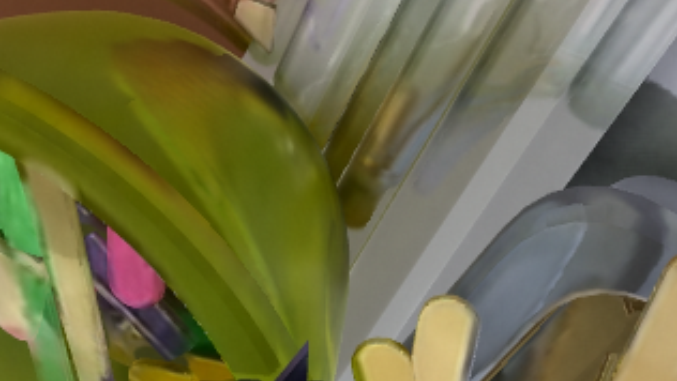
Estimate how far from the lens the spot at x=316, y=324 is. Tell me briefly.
Around 6.4 inches.

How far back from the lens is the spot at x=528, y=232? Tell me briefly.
Looks like 6.2 inches.

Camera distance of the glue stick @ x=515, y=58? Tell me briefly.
I'd estimate 7.1 inches.

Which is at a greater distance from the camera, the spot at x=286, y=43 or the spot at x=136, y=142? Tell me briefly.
The spot at x=286, y=43 is further away.

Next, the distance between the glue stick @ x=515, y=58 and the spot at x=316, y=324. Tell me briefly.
My estimate is 2.3 inches.

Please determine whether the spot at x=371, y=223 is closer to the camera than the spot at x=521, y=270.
No.

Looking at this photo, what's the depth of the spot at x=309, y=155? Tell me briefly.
The depth is 7.2 inches.

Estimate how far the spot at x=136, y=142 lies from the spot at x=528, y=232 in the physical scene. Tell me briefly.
I'd say 2.3 inches.

